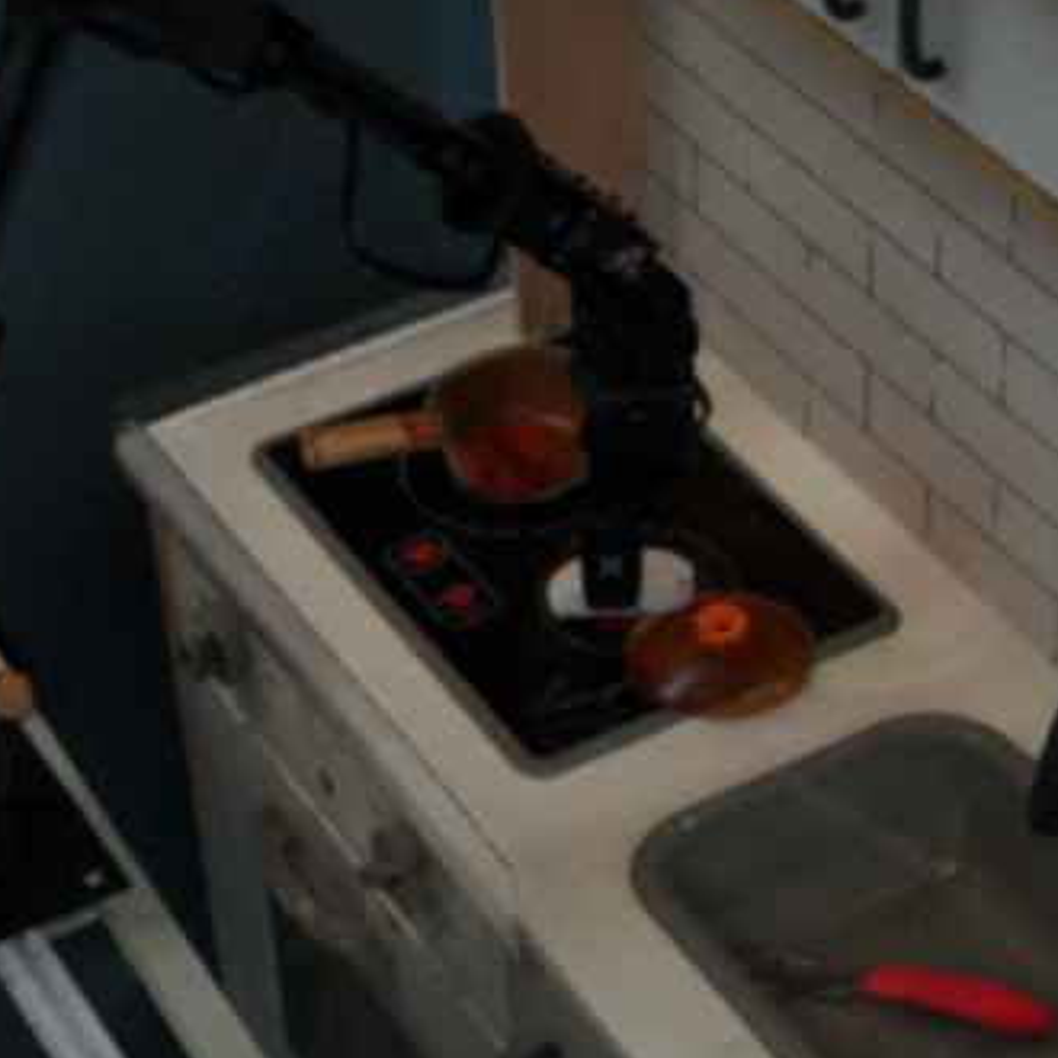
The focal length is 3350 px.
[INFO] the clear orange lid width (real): 0.08 meters
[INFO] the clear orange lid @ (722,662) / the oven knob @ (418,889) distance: 0.17 meters
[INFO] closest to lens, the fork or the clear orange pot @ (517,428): the fork
